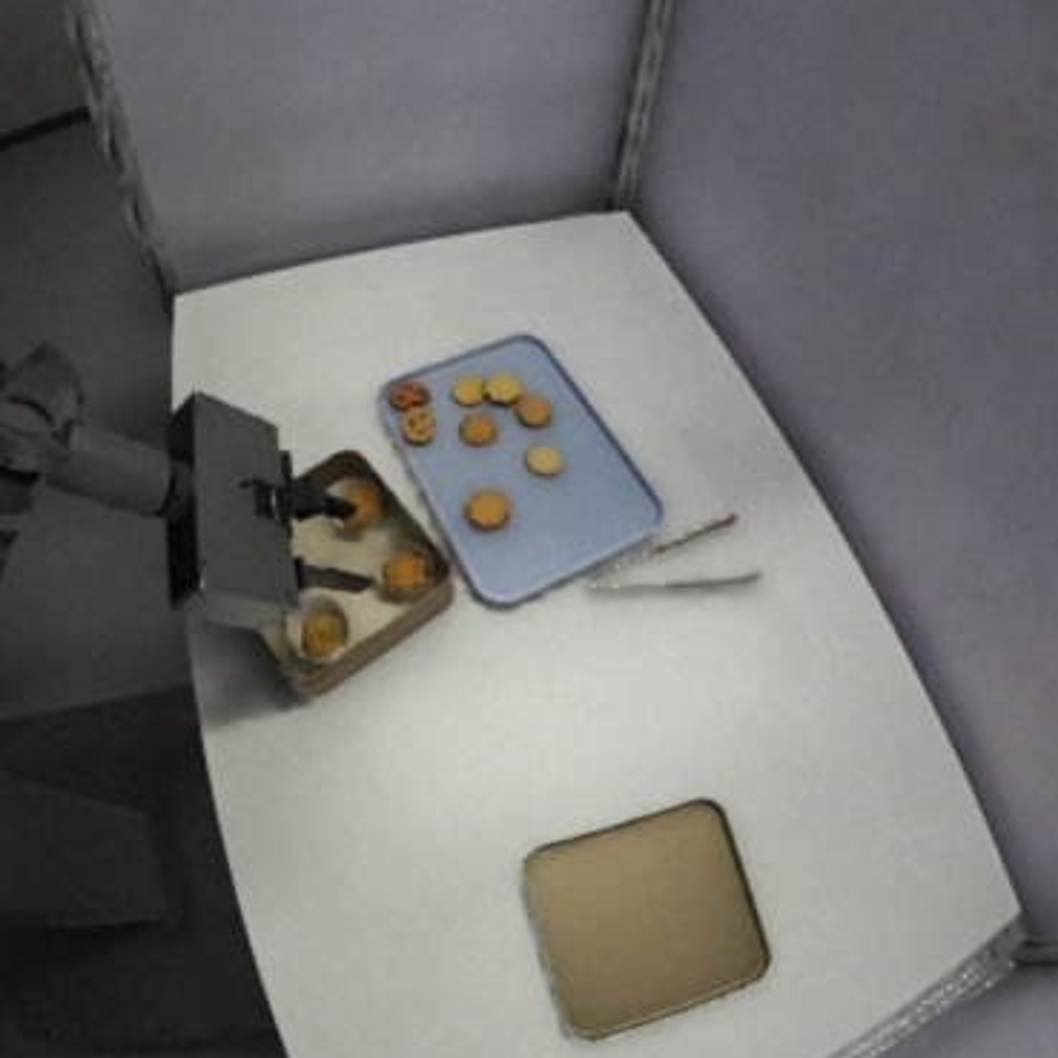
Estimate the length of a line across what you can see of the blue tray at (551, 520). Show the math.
Physical size ≈ 21.8 cm
Opposite edges: (430, 504), (598, 414)
Size in pixels = √((598 - 430)² + (504 - 414)²) = 191 px
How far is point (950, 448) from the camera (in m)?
0.542
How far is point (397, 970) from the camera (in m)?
0.434
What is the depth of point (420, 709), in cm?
57.1
